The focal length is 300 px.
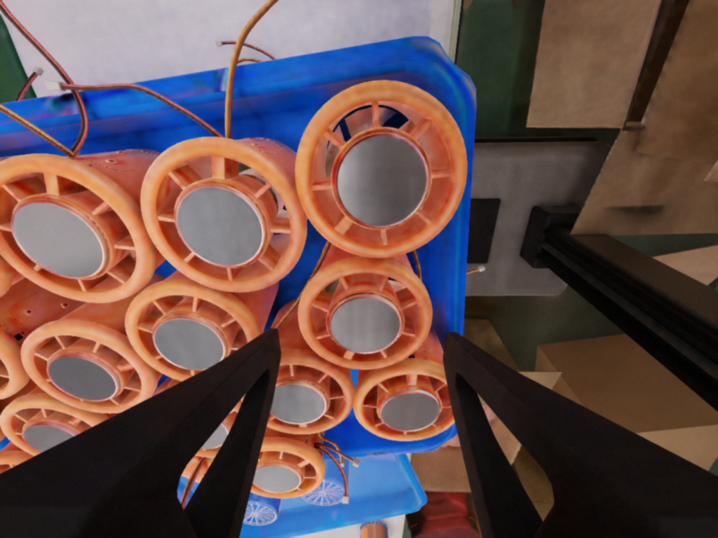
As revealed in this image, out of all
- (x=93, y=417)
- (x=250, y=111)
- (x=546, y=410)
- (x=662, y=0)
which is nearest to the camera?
(x=546, y=410)

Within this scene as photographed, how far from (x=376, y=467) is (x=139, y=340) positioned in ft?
1.199

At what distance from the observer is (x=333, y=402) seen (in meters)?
0.165

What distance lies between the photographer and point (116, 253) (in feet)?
0.369

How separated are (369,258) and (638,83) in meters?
0.789

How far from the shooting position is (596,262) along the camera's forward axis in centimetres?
60.4

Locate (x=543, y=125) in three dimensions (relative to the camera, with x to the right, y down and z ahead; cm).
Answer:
(42.4, -33.0, 68.6)

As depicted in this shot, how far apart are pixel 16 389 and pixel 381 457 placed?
0.354 meters

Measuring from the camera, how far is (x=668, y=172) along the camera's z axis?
2.127 ft

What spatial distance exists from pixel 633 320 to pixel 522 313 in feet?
2.474

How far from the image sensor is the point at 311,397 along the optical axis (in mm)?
144

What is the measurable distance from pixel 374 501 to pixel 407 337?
15.98 inches

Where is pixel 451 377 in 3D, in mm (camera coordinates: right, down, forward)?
(33, 38, 105)

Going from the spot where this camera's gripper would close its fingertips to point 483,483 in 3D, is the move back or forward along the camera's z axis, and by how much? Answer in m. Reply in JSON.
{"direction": "back", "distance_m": 0.031}

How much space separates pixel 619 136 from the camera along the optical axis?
0.616 meters

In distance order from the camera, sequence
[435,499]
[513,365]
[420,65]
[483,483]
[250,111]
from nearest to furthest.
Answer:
[483,483] < [420,65] < [250,111] < [513,365] < [435,499]

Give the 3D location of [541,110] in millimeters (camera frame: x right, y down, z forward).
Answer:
(415, -361, 679)

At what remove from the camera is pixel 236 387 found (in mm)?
77

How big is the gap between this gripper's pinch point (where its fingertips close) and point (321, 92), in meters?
0.101

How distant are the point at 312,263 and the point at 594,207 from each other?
774 millimetres

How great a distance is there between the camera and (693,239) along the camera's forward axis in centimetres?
109.9

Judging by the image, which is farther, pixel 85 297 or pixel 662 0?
pixel 662 0

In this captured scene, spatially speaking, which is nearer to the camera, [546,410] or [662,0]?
[546,410]

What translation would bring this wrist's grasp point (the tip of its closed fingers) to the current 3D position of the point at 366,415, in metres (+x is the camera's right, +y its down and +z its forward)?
(0.003, 0.049, 0.044)

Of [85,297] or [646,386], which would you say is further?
[646,386]

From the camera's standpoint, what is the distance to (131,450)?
47mm

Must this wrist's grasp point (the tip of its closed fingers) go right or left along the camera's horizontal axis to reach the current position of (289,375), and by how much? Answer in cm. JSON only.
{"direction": "left", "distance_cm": 3.4}
